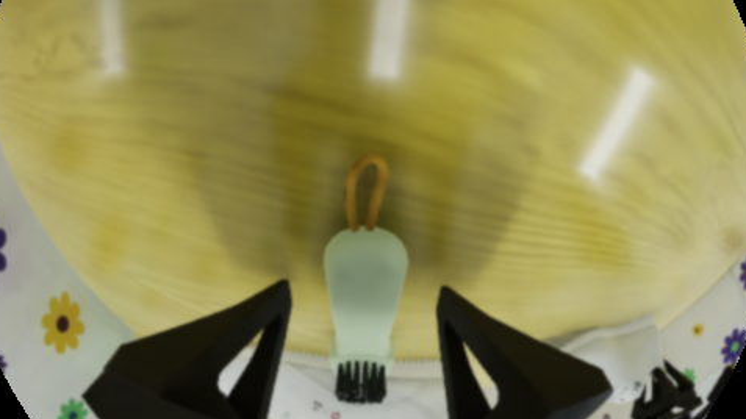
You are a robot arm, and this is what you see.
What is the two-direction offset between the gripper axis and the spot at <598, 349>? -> 8.3 in to the right and 4.5 in down
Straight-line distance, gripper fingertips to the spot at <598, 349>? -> roughly 9.5 in
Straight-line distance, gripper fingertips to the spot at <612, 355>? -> roughly 10.6 in
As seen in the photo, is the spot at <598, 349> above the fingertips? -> no
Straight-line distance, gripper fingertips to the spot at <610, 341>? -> roughly 11.0 in
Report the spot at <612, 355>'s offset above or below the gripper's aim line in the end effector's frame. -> 5.0 in down
